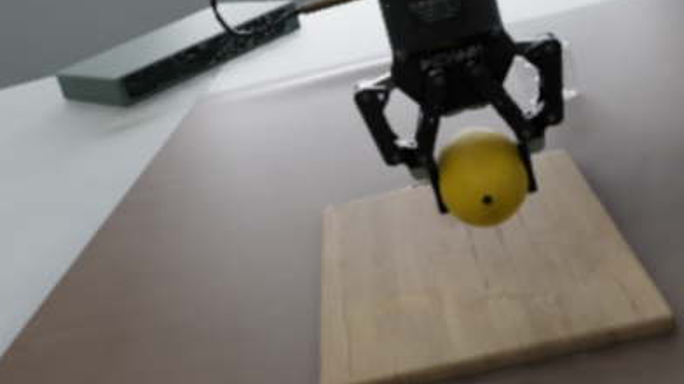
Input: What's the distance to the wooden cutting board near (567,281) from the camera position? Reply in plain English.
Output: Around 30.5 in.
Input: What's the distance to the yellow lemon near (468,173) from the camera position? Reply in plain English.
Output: Around 27.5 in.
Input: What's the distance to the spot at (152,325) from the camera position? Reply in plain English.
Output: Around 36.2 in.
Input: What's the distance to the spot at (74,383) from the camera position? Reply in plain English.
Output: Around 33.7 in.
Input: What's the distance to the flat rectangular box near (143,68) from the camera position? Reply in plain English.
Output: Around 67.2 in.
